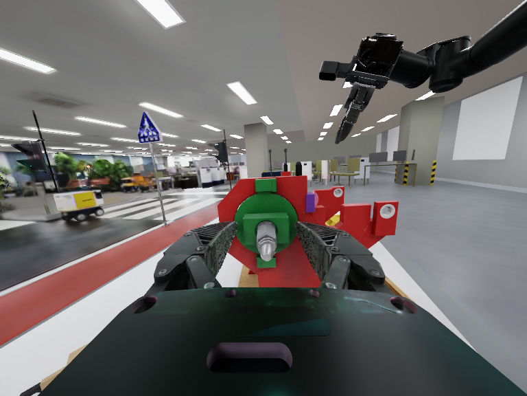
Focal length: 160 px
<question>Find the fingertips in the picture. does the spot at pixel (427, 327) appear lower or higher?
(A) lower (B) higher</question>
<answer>(A)</answer>
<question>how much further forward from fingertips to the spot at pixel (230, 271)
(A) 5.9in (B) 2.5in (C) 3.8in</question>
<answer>(A)</answer>
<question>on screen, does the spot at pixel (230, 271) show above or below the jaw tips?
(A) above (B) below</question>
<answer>(B)</answer>
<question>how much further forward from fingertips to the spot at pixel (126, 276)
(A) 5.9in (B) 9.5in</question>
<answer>(A)</answer>
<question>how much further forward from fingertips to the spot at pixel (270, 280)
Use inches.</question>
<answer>0.2in</answer>
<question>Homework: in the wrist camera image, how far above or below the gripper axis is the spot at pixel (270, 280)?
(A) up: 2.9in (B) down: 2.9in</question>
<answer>(B)</answer>
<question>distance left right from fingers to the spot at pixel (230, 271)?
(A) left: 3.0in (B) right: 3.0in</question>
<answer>(A)</answer>
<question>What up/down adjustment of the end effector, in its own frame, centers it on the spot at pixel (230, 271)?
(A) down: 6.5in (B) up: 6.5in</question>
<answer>(A)</answer>
